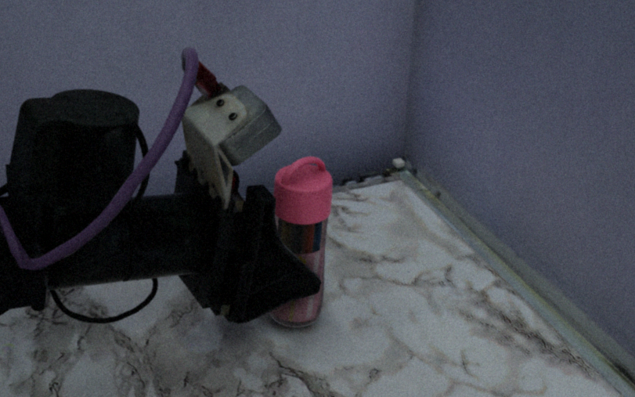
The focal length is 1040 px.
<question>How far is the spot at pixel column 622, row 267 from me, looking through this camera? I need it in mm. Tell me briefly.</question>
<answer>Its depth is about 793mm.</answer>
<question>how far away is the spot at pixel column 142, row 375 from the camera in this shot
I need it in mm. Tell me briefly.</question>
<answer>Depth: 759mm.</answer>
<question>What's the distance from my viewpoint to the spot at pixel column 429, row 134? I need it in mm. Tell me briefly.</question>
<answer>It's roughly 1030mm from the lens.</answer>
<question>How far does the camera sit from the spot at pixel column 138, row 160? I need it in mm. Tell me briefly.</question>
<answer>About 964mm.</answer>
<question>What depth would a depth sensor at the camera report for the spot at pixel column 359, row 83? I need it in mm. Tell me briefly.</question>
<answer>Estimated at 1028mm.</answer>
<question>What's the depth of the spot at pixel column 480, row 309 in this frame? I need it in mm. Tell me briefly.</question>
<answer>Around 842mm.</answer>
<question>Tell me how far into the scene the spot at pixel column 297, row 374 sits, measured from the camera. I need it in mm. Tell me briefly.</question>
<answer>766mm, roughly.</answer>
